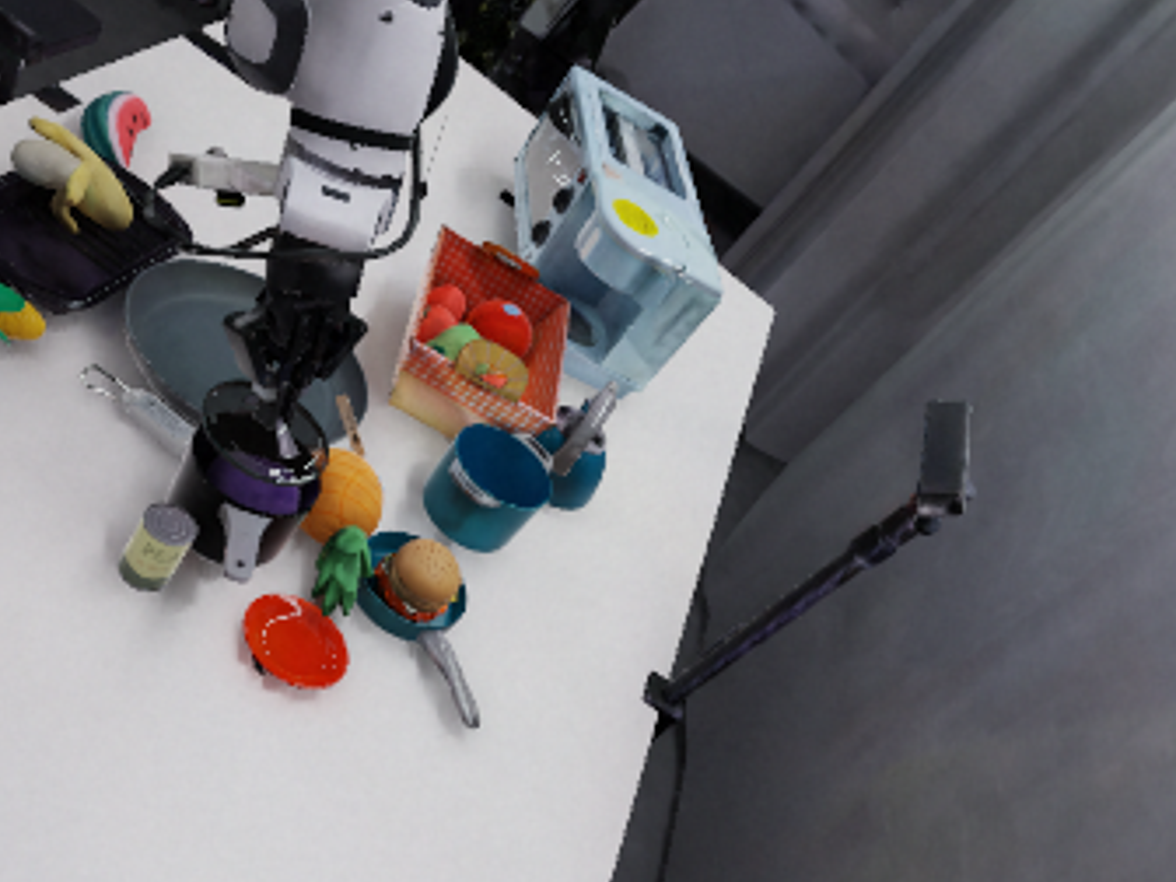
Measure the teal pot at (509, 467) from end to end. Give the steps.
Physical span ≈ 10.8 cm
Edges: (444, 453), (531, 518)
Apparent span = √((531 - 444)² + (518 - 453)²) = 109 px
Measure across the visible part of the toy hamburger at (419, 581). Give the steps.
Physical span ≈ 7.1 cm
Edges: (401, 549), (439, 615)
Apparent span = √((439 - 401)² + (615 - 549)²) = 76 px
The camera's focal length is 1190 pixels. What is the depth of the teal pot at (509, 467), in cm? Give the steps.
Depth = focal length × physical span / apparent span = 1190 × 10.8 / 109 = 117.9 cm
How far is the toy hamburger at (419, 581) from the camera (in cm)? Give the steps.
Depth = focal length × physical span / apparent span = 1190 × 7.1 / 76 = 111.2 cm
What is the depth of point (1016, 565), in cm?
173.6
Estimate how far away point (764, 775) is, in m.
2.036
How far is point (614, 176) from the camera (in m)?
1.511
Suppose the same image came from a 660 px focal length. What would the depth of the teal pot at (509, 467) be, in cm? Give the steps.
Depth = focal length × physical span / apparent span = 660 × 10.8 / 109 = 65.4 cm
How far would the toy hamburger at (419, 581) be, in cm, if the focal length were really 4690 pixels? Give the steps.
Depth = focal length × physical span / apparent span = 4690 × 7.1 / 76 = 438.1 cm
